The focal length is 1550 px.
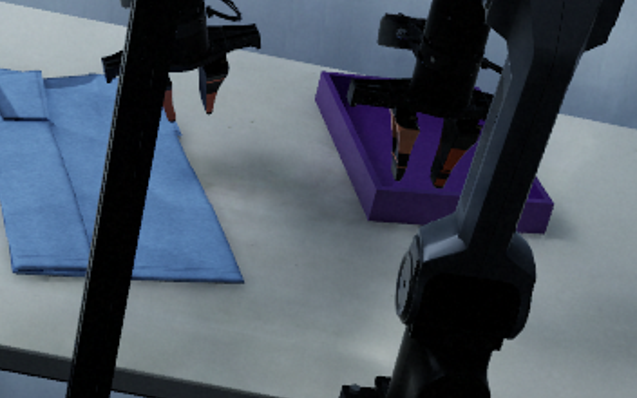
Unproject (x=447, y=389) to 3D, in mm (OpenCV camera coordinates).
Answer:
(100, 147, 1205)

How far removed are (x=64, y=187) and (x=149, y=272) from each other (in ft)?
0.51

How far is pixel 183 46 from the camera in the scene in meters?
1.55

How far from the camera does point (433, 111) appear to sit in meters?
1.39

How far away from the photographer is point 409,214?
64.64 inches

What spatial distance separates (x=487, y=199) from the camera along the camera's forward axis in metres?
1.14

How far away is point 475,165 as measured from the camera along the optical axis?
116.0 centimetres

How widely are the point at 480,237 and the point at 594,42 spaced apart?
0.562 feet

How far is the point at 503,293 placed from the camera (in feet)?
3.94

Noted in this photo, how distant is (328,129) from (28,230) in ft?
1.50

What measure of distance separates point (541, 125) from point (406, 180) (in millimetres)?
630

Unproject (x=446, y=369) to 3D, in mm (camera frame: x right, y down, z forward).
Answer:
(98, 131, 1201)

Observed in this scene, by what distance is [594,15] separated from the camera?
1067mm

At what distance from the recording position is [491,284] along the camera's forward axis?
1.20m

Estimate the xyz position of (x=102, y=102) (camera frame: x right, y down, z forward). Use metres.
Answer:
(-0.241, -0.108, 1.726)

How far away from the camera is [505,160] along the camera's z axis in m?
1.12
